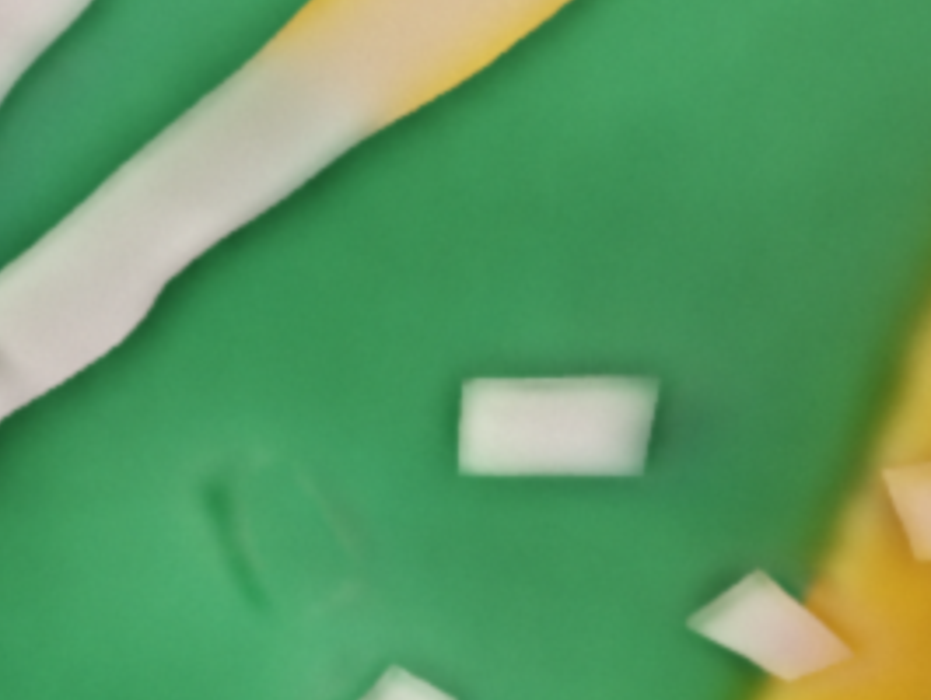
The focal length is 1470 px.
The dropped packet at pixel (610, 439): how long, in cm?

Approx. 4 centimetres.

